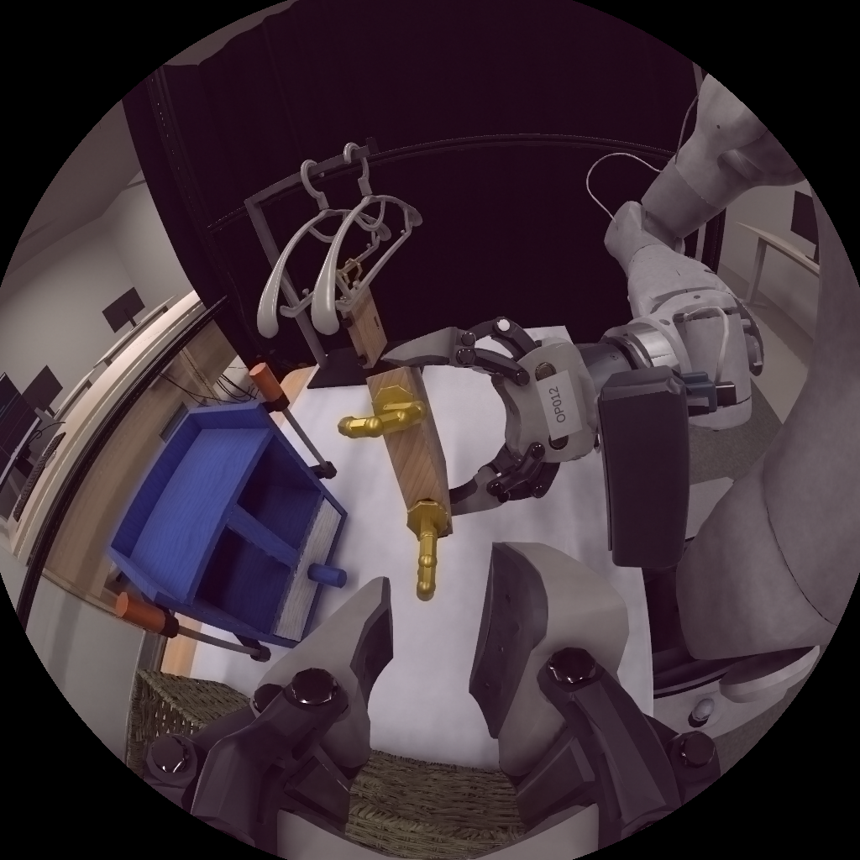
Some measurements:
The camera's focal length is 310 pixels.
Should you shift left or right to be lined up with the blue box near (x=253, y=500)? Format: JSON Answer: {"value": "left"}
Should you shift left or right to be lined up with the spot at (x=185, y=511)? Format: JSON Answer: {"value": "left"}
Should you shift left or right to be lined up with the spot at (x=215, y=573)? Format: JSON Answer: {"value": "left"}
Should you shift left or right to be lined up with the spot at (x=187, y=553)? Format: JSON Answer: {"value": "left"}
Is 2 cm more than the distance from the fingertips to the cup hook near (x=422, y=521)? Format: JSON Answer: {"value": false}
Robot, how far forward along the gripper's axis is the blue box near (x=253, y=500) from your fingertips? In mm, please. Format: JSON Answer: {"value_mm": 216}
